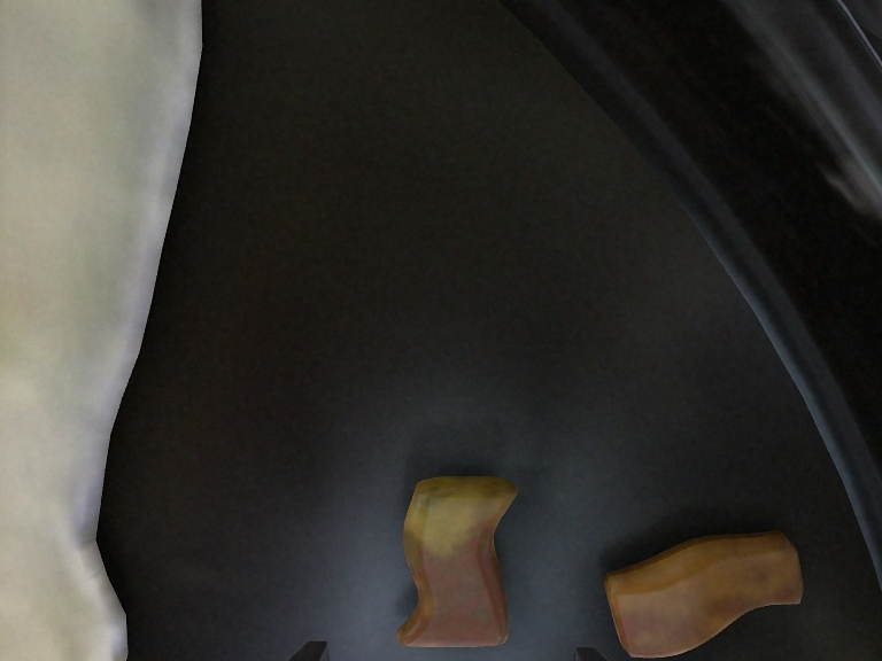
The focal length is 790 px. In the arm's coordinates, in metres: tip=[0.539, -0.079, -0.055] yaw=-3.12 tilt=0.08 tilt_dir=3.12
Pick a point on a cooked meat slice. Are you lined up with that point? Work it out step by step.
Cooked meat slice: pixel (466, 551)
Where the gripper would land: (443, 601)
Gap right in the picture ≈ 0.004 m
Gap up in the picture ≈ 0.009 m
Picture right, in the arm's axes = (cos(yaw), sin(yaw)) = (cos(-3.12), sin(-3.12)) = (-1.000, -0.022)
Picture up, in the arm's axes = (-sin(yaw), cos(yaw)) = (0.022, -1.000)
Move = gap right × picture right + gap up × picture up = 0.004 × (-1.000, -0.022) + 0.009 × (0.022, -1.000) = (-0.004, -0.009) m
Target = tip + move = (0.539, -0.079) + (-0.004, -0.009) = (0.535, -0.088) m
Length of the move = √((-0.004)² + (-0.009)²) = 0.010 m
Lined up (within 0.02 m)? 0.010 < 0.02, so yes
